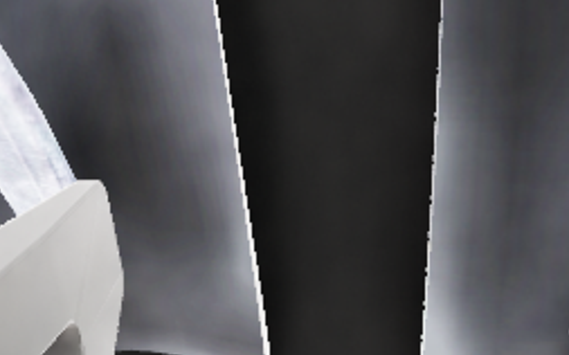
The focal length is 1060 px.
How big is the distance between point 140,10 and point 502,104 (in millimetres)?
118

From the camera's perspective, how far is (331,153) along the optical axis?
0.378 metres

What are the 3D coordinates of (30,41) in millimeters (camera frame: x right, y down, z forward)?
(-76, -41, 330)

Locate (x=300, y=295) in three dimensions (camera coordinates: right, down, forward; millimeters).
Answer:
(6, 43, 393)

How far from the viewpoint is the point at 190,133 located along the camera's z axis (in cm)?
33.7

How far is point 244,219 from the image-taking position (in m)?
0.349

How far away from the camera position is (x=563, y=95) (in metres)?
0.339

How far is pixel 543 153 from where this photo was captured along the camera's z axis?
0.345m

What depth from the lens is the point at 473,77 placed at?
13.33 inches

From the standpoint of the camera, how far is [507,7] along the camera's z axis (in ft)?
1.098

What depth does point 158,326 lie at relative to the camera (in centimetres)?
38.8

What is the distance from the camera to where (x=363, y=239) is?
15.18 inches

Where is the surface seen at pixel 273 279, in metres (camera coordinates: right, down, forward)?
(-0.004, 0.038, 0.393)
